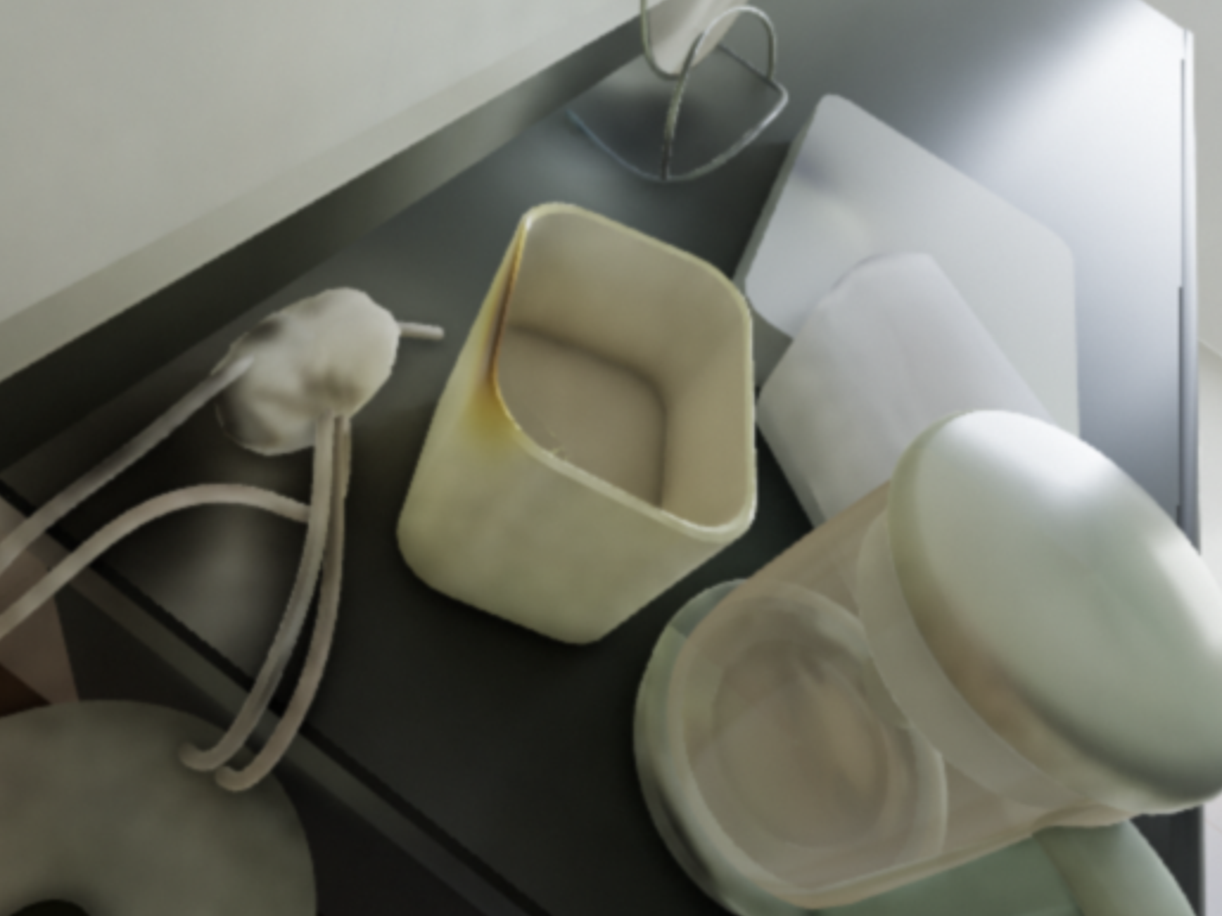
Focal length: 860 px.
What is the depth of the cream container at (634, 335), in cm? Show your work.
True span: about 18.1 cm
Edge pixels: (525, 626), (685, 251)
Apparent span = sqrt((685 - 525)^2 + (626 - 251)^2) = 408 px
Depth = focal length * true span / apparent span = 860 * 18.1 / 408 = 38.2 cm
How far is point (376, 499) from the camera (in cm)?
40.6
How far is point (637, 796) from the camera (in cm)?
37.3
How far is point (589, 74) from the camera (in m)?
0.67
